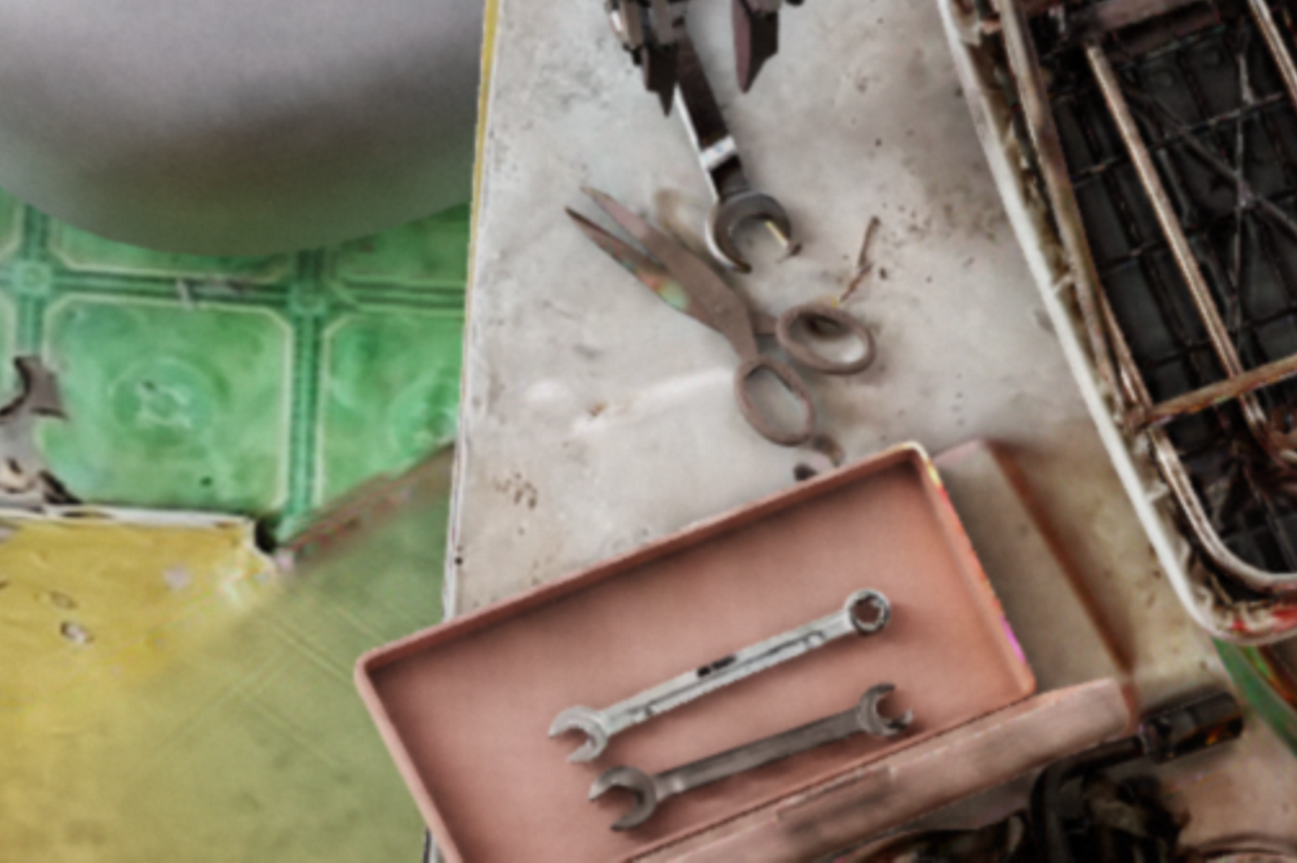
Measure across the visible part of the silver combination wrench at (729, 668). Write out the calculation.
Real span ≈ 13.0 cm
Endpoints: (586, 732), (885, 600)
Span in the image = √((885 - 586)² + (732 - 600)²) = 327 px
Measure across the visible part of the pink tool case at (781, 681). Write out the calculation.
Real span ≈ 24.2 cm
Endpoints: (426, 821), (997, 597)
Span in the image = √((997 - 426)² + (821 - 597)²) = 613 px
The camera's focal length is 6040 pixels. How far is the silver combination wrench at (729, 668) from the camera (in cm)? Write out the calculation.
Depth = focal length × real span / span in the image = 6040 × 13.0 / 327 = 240.1 cm
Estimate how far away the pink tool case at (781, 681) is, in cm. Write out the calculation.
Depth = focal length × real span / span in the image = 6040 × 24.2 / 613 = 238.4 cm
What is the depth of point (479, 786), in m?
2.33
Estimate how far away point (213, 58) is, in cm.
293.7
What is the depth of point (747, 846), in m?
2.20
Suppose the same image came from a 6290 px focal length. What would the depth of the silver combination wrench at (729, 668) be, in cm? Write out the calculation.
Depth = focal length × real span / span in the image = 6290 × 13.0 / 327 = 250.1 cm
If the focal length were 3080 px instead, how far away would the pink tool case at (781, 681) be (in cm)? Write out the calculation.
Depth = focal length × real span / span in the image = 3080 × 24.2 / 613 = 121.6 cm
